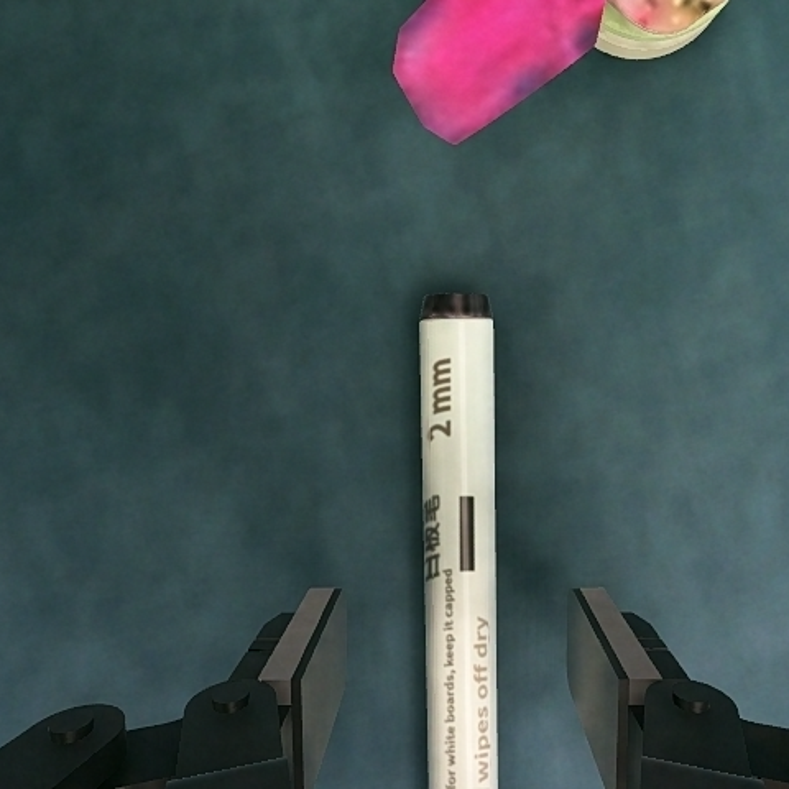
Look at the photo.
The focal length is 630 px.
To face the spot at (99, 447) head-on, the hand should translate 8.4 centimetres to the left and 3.5 centimetres up.
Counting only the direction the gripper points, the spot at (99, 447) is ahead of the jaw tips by 2.4 centimetres.
